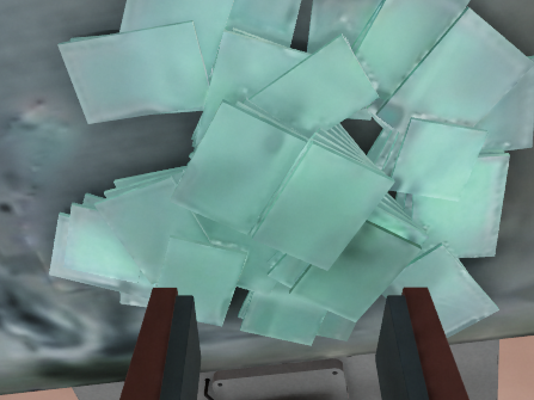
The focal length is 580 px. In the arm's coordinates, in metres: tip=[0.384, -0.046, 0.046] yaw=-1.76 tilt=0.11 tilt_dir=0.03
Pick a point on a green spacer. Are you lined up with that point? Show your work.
Green spacer: at (335, 194)
Going straight down, the gripper lands at: (288, 185)
Offset right in the image ≈ 0.012 m
Offset up in the image ≈ -0.003 m
Image right, in the arm's axes = (cos(yaw), sin(yaw)) = (cos(-1.76), sin(-1.76)) = (-0.188, -0.982)
Image up, in the arm's axes = (-sin(yaw), cos(yaw)) = (0.982, -0.188)
Move = offset right × image right + offset up × image up = 0.012 × (-0.188, -0.982) + (-0.003) × (0.982, -0.188) = (-0.005, -0.011) m
Target = tip + move = (0.384, -0.046) + (-0.005, -0.011) = (0.379, -0.057) m
Length of the move = √((-0.005)² + (-0.011)²) = 0.012 m
Lined up (within 0.02 m)? 0.012 < 0.02, so yes
